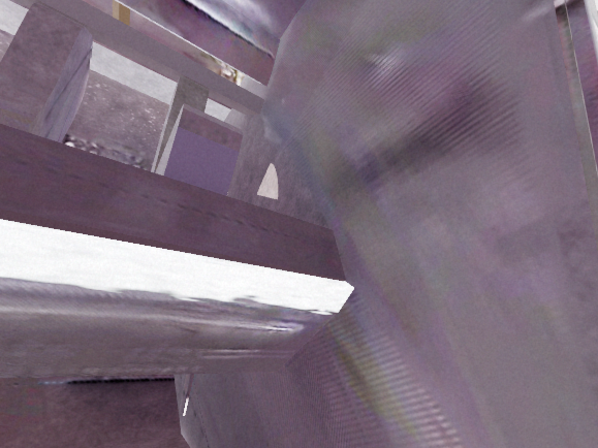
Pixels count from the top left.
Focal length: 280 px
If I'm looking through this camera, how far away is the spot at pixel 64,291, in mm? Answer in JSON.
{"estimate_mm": 100}

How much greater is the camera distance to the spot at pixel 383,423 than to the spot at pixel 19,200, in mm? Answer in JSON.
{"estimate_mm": 36}

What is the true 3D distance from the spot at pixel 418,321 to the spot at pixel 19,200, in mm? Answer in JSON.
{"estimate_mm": 155}

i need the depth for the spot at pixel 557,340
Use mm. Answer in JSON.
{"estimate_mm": 85}

